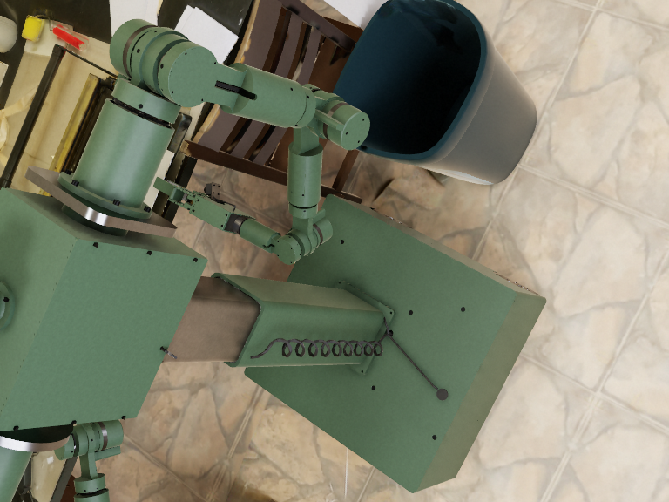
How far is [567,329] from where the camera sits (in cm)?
216.1

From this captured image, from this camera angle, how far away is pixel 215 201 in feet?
5.549

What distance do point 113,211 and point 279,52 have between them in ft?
2.442

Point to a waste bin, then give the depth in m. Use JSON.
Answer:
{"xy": [435, 100], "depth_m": 2.282}

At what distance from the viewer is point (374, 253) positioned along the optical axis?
2105 millimetres

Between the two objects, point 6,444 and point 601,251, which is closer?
point 6,444

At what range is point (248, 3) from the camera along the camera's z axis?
69.40 inches

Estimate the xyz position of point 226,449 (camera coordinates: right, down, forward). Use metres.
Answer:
(-0.338, 0.622, 2.632)

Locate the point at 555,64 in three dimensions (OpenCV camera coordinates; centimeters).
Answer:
(59.3, -50.2, 225.0)

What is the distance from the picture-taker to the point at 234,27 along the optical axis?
1774 millimetres

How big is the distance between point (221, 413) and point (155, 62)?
1.687 m

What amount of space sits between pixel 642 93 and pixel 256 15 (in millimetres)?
1044

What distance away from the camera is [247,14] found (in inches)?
69.54

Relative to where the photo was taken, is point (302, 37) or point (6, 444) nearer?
point (6, 444)

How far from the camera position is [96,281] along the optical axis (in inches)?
46.40

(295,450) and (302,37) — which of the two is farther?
(295,450)

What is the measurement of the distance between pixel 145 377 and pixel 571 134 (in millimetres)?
1355

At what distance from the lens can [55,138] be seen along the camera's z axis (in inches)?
78.74
